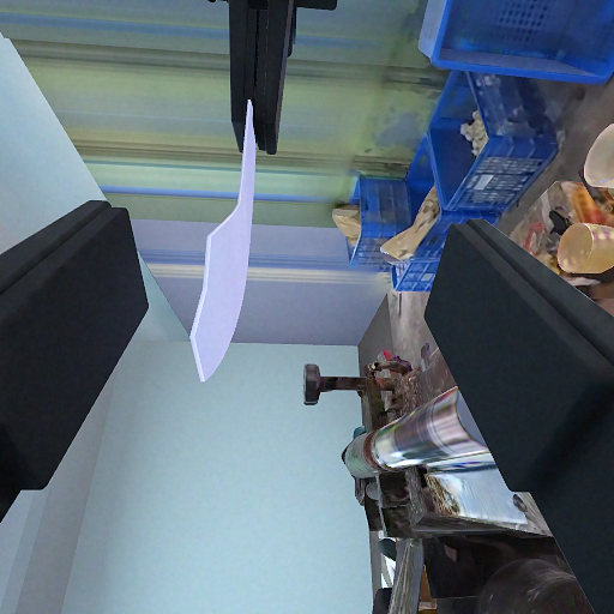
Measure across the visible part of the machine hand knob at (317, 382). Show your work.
Actual size ≈ 3.9 cm
Opposite edges: (317, 366), (317, 404)
Apparent size = 404 - 366 = 38 px
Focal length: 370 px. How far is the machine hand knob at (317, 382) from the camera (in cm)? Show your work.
Distance from the camera = focal length * actual size / apparent size = 370 * 3.9 / 38 = 38.0 cm
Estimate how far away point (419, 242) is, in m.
1.873
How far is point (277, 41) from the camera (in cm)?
12.8
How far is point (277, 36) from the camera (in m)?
0.128
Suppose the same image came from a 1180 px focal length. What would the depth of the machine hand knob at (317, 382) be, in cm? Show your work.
Distance from the camera = focal length * actual size / apparent size = 1180 * 3.9 / 38 = 121.1 cm
